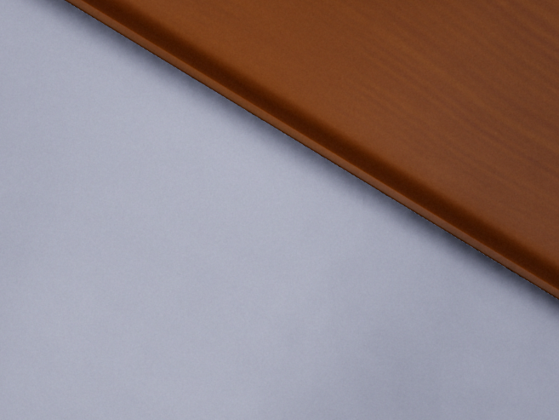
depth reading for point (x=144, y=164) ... 24 centimeters
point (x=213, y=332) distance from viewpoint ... 25 centimeters
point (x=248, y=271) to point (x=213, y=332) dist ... 2 centimeters
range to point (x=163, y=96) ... 24 centimeters
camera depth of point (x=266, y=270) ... 25 centimeters
